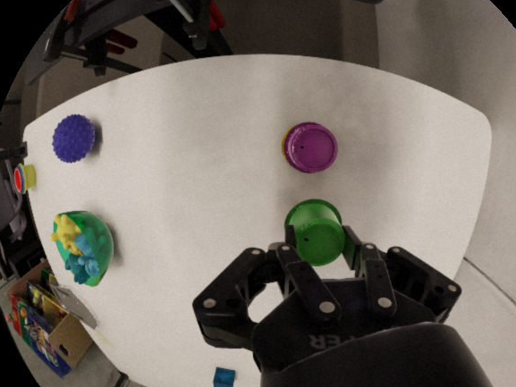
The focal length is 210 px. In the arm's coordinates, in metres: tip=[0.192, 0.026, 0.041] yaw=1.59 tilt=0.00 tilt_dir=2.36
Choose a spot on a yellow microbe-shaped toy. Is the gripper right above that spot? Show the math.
Yellow microbe-shaped toy: pixel (64, 231)
Where the gripper would land: (302, 196)
Offset right in the image ≈ -0.389 m
Offset up in the image ≈ -0.030 m
Image right, in the arm's axes = (cos(yaw), sin(yaw)) = (cos(1.59), sin(1.59)) = (-0.019, 1.000)
Image up, in the arm's axes = (-sin(yaw), cos(yaw)) = (-1.000, -0.019)
Move = offset right * image right + offset up * image up = -0.389 * (-0.019, 1.000) + (-0.030) * (-1.000, -0.019) = (0.037, -0.388) m
Target = tip + move = (0.192, 0.026) + (0.037, -0.388) = (0.229, -0.362) m
Length of the move = sqrt(0.037^2 + (-0.388)^2) = 0.390 m
Lined up (within 0.02 m)? 0.390 >= 0.02, so no
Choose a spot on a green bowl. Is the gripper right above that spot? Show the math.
Green bowl: pixel (85, 219)
Where the gripper would land: (302, 196)
Offset right in the image ≈ -0.365 m
Offset up in the image ≈ -0.023 m
Image right, in the arm's axes = (cos(yaw), sin(yaw)) = (cos(1.59), sin(1.59)) = (-0.019, 1.000)
Image up, in the arm's axes = (-sin(yaw), cos(yaw)) = (-1.000, -0.019)
Move = offset right * image right + offset up * image up = -0.365 * (-0.019, 1.000) + (-0.023) * (-1.000, -0.019) = (0.030, -0.365) m
Target = tip + move = (0.192, 0.026) + (0.030, -0.365) = (0.222, -0.339) m
Length of the move = sqrt(0.030^2 + (-0.365)^2) = 0.366 m
Lined up (within 0.02 m)? 0.366 >= 0.02, so no
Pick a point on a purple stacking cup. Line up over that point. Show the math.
Purple stacking cup: pixel (317, 149)
Where the gripper would land: (302, 196)
Offset right in the image ≈ 0.004 m
Offset up in the image ≈ 0.069 m
Image right, in the arm's axes = (cos(yaw), sin(yaw)) = (cos(1.59), sin(1.59)) = (-0.019, 1.000)
Image up, in the arm's axes = (-sin(yaw), cos(yaw)) = (-1.000, -0.019)
Move = offset right * image right + offset up * image up = 0.004 * (-0.019, 1.000) + 0.069 * (-1.000, -0.019) = (-0.069, 0.003) m
Target = tip + move = (0.192, 0.026) + (-0.069, 0.003) = (0.123, 0.029) m
Length of the move = sqrt((-0.069)^2 + 0.003^2) = 0.069 m
Already lined up (within 0.02 m)? 0.069 >= 0.02, so no
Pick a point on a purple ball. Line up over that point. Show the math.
Purple ball: pixel (74, 143)
Where the gripper would land: (302, 196)
Offset right in the image ≈ -0.353 m
Offset up in the image ≈ 0.106 m
Image right, in the arm's axes = (cos(yaw), sin(yaw)) = (cos(1.59), sin(1.59)) = (-0.019, 1.000)
Image up, in the arm's axes = (-sin(yaw), cos(yaw)) = (-1.000, -0.019)
Move = offset right * image right + offset up * image up = -0.353 * (-0.019, 1.000) + 0.106 * (-1.000, -0.019) = (-0.099, -0.355) m
Target = tip + move = (0.192, 0.026) + (-0.099, -0.355) = (0.093, -0.329) m
Length of the move = sqrt((-0.099)^2 + (-0.355)^2) = 0.369 m
Already lined up (within 0.02 m)? 0.369 >= 0.02, so no
